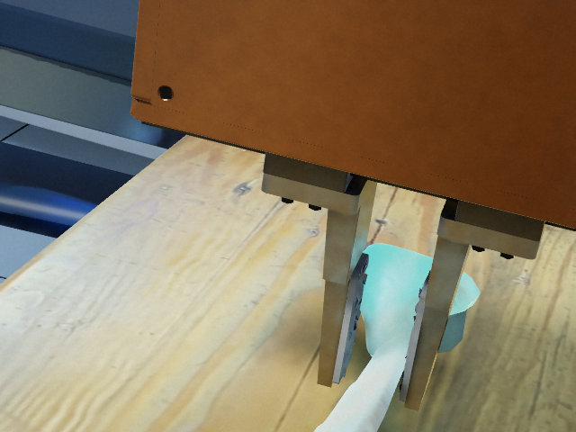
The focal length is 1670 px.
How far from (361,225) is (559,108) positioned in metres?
0.077

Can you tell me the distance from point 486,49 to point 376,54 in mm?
29

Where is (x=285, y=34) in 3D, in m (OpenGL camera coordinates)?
(-0.001, 0.047, -0.434)

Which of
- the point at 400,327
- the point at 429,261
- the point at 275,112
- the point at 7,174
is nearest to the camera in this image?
the point at 275,112

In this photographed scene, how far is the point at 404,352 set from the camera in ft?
1.639

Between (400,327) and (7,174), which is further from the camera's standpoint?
(7,174)

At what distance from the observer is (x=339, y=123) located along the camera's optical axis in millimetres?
441

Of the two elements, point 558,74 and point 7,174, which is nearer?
point 558,74

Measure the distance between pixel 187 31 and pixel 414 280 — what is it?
0.452ft

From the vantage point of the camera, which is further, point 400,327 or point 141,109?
point 400,327

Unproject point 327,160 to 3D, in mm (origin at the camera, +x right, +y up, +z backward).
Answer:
(11, 15, -448)

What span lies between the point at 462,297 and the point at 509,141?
11.3cm

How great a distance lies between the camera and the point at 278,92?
0.442 m

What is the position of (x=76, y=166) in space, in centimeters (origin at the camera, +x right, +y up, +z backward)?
(-12.7, 3.0, -99.9)

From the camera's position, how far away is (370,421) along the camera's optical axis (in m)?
0.460

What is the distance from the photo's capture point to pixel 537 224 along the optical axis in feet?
1.453

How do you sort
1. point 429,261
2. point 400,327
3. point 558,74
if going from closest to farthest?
point 558,74, point 400,327, point 429,261

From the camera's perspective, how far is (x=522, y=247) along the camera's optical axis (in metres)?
0.447

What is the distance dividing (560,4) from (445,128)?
46 mm

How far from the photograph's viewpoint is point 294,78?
1.440ft

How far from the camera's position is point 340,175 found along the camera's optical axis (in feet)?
1.484

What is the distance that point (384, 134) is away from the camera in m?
0.439
